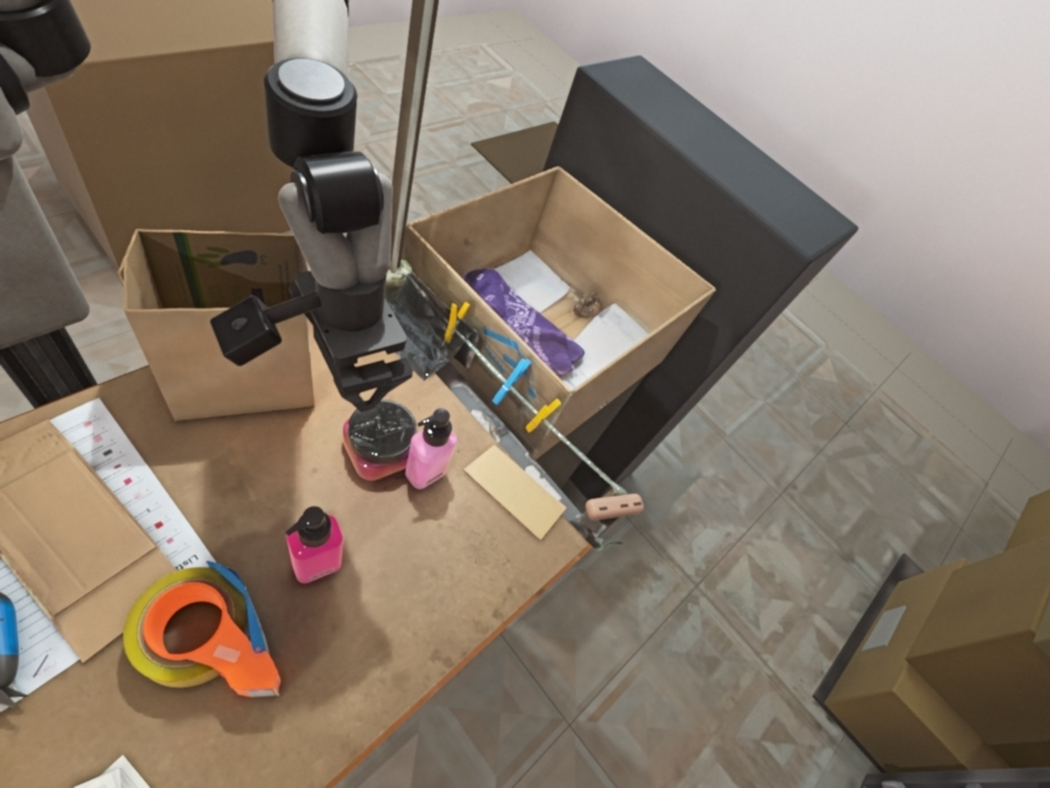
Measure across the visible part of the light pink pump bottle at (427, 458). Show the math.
True span ≈ 5.9 cm
Opposite edges: (408, 455), (449, 462)
Apparent span = √((449 - 408)² + (462 - 455)²) = 42 px
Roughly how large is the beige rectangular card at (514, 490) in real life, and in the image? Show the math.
True span ≈ 14.8 cm
Opposite edges: (477, 458), (553, 524)
Apparent span = √((553 - 477)² + (524 - 458)²) = 101 px
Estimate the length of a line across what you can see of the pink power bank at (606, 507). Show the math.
True span ≈ 8.6 cm
Opposite edges: (586, 510), (642, 502)
Apparent span = √((642 - 586)² + (510 - 502)²) = 57 px
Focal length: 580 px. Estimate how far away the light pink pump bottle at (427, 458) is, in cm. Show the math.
Distance = focal length · true span / apparent span = 580 · 5.9 / 42 = 81.5 cm
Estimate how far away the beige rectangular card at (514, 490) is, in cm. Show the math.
Distance = focal length · true span / apparent span = 580 · 14.8 / 101 = 85.0 cm
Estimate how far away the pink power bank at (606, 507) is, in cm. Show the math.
Distance = focal length · true span / apparent span = 580 · 8.6 / 57 = 87.5 cm
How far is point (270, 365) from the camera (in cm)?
73.0
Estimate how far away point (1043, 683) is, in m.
1.29
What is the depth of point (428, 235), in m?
1.07
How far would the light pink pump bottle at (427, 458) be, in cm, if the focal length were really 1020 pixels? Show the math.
Distance = focal length · true span / apparent span = 1020 · 5.9 / 42 = 143.3 cm
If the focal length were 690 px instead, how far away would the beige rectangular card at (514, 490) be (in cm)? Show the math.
Distance = focal length · true span / apparent span = 690 · 14.8 / 101 = 101.1 cm
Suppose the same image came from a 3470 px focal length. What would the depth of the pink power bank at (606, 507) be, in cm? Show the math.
Distance = focal length · true span / apparent span = 3470 · 8.6 / 57 = 523.5 cm
